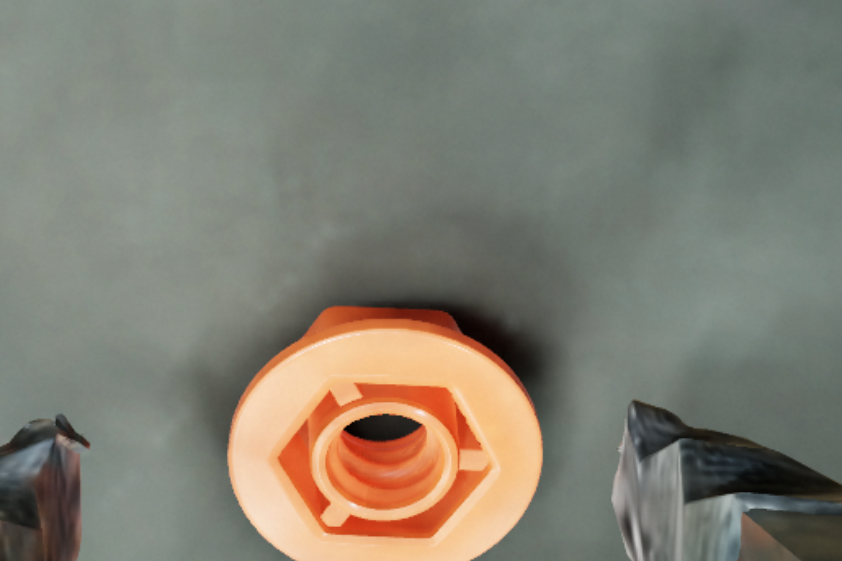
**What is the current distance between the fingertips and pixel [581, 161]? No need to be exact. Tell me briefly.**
4 centimetres, roughly.

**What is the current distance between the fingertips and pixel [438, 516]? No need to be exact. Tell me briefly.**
3 centimetres, roughly.

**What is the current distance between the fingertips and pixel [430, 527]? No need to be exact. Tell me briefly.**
3 centimetres, roughly.

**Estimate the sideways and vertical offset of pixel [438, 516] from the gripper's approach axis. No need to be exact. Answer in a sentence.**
The alignment correction needed for pixel [438, 516] in gripper coordinates is 1 centimetre to the right and 2 centimetres down.

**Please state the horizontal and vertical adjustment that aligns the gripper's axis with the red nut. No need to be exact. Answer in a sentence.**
Jog 0 centimetres to the right and 2 centimetres down.

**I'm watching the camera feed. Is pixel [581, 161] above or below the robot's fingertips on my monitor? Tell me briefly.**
Pixel [581, 161] appears above the robot's fingertips in the image.

